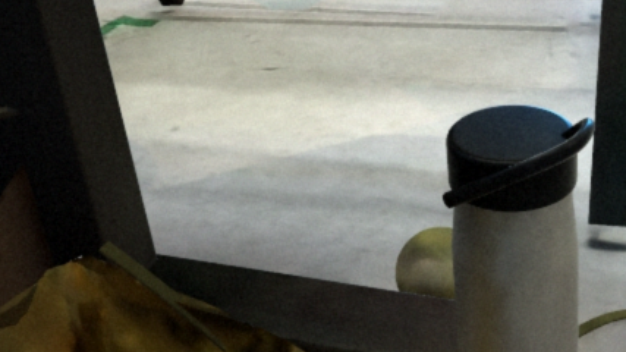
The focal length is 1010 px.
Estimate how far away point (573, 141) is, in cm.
38.6
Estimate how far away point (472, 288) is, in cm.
45.1
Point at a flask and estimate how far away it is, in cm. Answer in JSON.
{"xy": [529, 160], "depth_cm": 38.3}
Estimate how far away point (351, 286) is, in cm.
67.4
